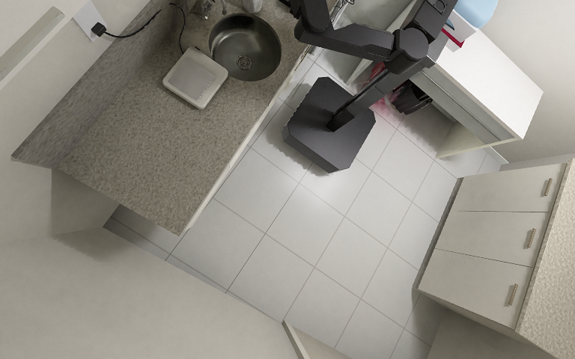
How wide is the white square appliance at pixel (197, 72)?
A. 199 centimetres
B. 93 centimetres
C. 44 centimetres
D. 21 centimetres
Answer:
D
